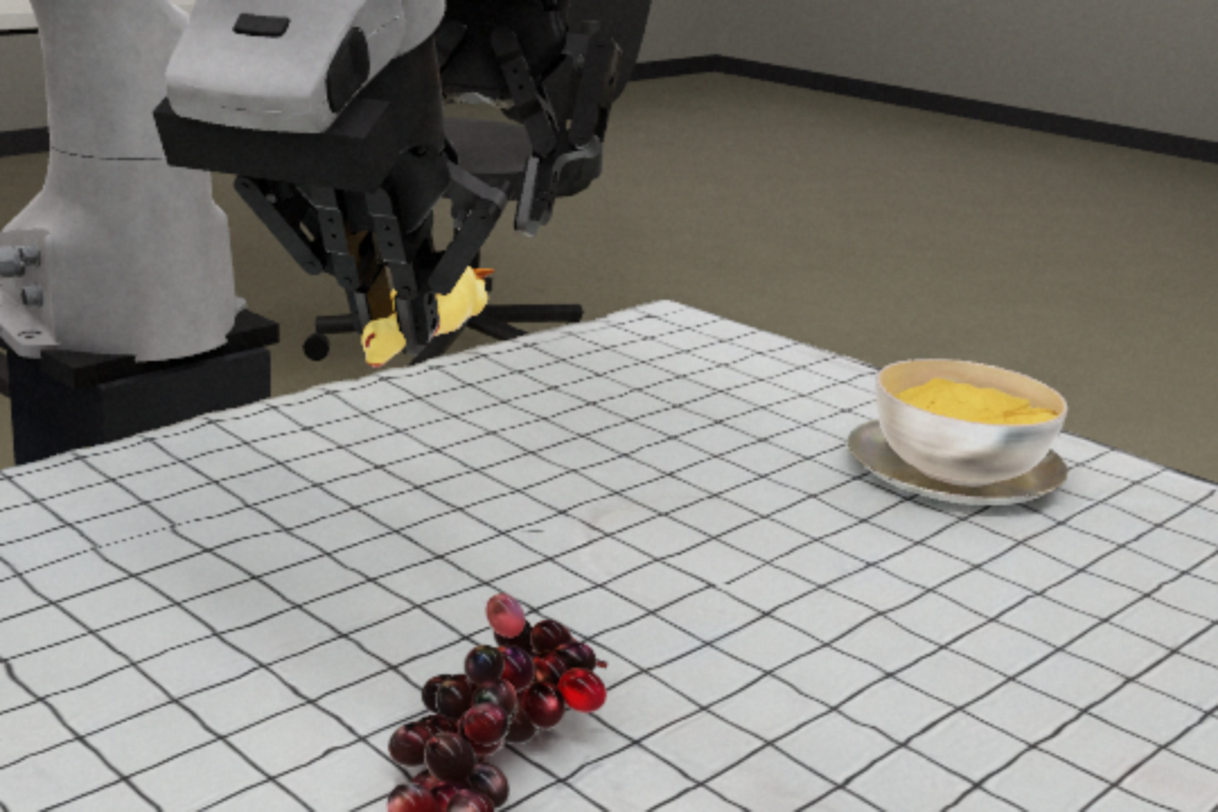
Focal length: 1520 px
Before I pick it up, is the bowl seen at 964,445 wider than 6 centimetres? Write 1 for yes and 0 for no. 1
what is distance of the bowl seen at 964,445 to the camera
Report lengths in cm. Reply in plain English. About 90.6 centimetres from the camera.
